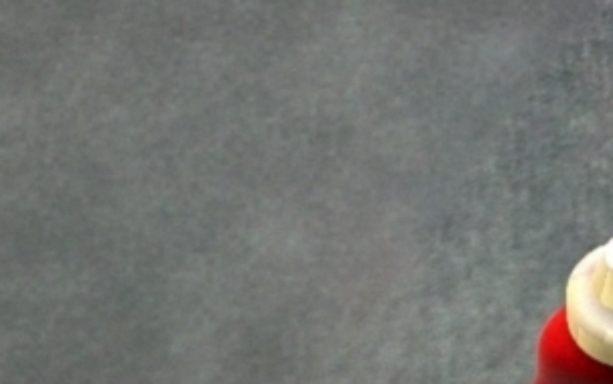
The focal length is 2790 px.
- camera range to the spot at pixel [520, 47]: 1189 millimeters.
- depth to the spot at pixel [84, 135]: 1186 millimeters.
- the spot at pixel [508, 224] depth estimate: 1136 millimeters.
- the spot at pixel [382, 82] range from camera: 1186 millimeters.
- camera-to-spot at pixel [1, 55] distance: 1216 millimeters.
- straight-line distance the spot at pixel [534, 218] to the spot at pixel [84, 135]: 197 millimeters.
- estimated depth of the spot at pixel [534, 218]: 1136 millimeters.
- the spot at pixel [33, 7] camera distance: 1231 millimeters.
